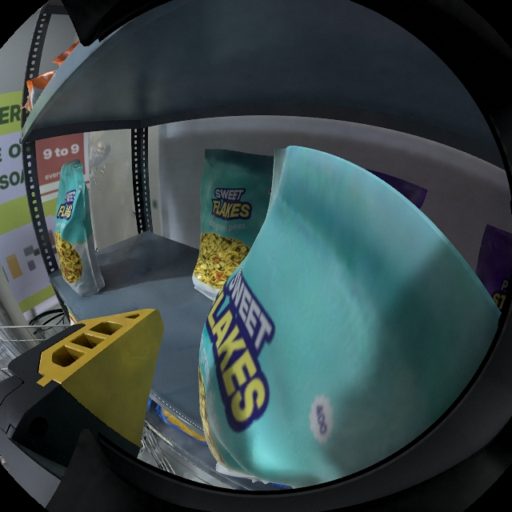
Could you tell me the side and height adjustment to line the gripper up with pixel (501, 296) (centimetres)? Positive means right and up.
(+37, -8)

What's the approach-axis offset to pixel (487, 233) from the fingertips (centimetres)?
14

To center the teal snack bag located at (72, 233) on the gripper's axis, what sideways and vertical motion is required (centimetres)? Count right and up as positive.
(-36, -5)

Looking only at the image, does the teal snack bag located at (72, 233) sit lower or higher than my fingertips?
higher

